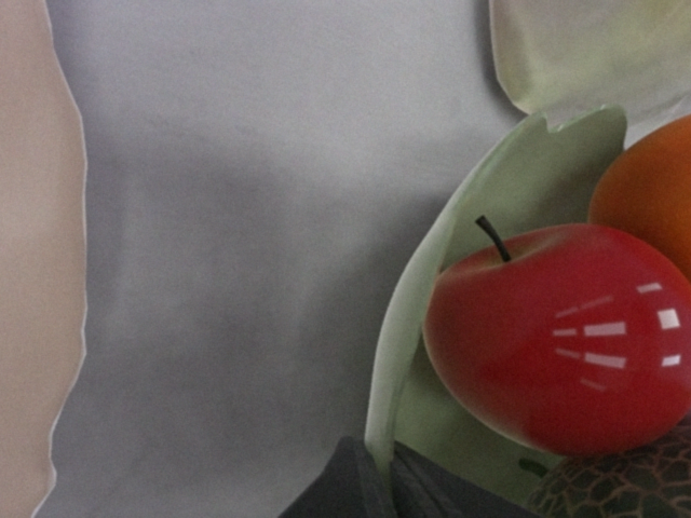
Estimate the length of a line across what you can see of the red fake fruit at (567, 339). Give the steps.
Actual size ≈ 6.7 cm
Edge pixels: (534, 448), (602, 225)
Size in pixels = √((602 - 534)² + (448 - 225)²) = 233 px
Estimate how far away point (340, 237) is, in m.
0.13
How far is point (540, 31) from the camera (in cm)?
15.6
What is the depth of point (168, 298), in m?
0.10
